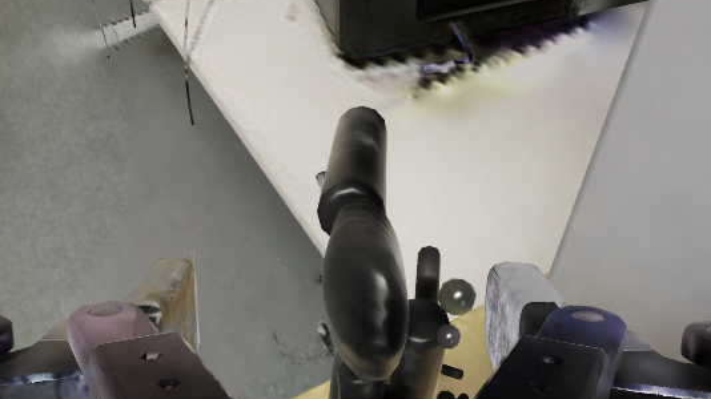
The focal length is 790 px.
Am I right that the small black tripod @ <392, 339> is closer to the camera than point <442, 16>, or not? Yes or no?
yes
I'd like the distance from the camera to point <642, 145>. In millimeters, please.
207
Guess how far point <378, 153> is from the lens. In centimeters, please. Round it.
22
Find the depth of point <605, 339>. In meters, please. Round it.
0.12
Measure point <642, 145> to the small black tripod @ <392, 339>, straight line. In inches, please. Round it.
4
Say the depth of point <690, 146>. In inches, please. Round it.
8
